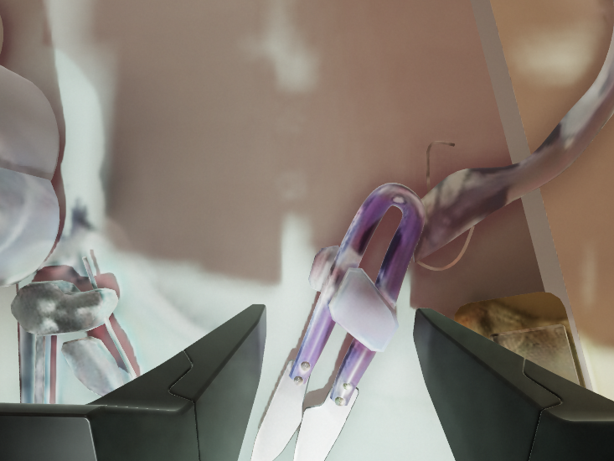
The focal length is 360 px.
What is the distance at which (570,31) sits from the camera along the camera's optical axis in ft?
0.385

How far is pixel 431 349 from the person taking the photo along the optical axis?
92 mm

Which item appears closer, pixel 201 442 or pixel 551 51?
pixel 201 442

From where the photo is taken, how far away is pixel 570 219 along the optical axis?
112 mm

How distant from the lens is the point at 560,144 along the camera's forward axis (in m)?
0.106

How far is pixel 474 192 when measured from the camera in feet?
0.367

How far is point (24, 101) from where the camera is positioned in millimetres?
136

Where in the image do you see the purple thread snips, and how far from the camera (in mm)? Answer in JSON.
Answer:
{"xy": [367, 321], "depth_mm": 108}

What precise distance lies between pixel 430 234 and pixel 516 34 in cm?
7.5

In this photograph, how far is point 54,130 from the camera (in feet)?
0.480

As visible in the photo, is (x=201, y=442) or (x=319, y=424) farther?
(x=319, y=424)

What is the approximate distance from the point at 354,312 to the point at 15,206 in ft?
0.407

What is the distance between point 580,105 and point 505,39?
0.113ft

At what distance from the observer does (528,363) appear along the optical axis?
71mm

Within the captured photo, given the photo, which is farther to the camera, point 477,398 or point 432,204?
point 432,204

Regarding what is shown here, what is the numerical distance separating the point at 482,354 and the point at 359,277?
0.043 metres

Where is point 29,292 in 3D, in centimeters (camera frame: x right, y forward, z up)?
(-10.7, 13.8, -2.4)

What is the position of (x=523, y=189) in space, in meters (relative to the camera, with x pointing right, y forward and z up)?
(0.067, 0.110, 0.013)
